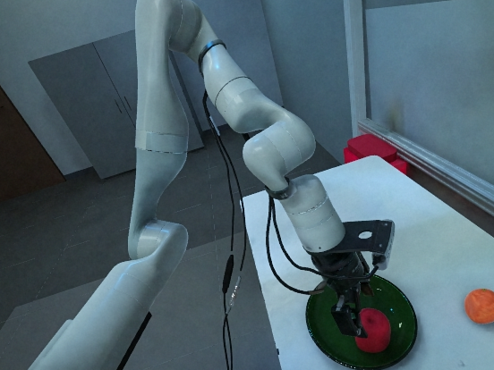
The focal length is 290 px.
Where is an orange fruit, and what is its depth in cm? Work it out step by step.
Pixel: (476, 306)
Edge pixels: (483, 288), (483, 323)
Size in the image = 323 − 288 = 35 px
Actual size ≈ 6.4 cm
Distance = focal length × actual size ÷ size in the image = 290 × 6.4 ÷ 35 = 53.0 cm
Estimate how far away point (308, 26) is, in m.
2.02
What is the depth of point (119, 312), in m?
0.43
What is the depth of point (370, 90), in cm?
147.8
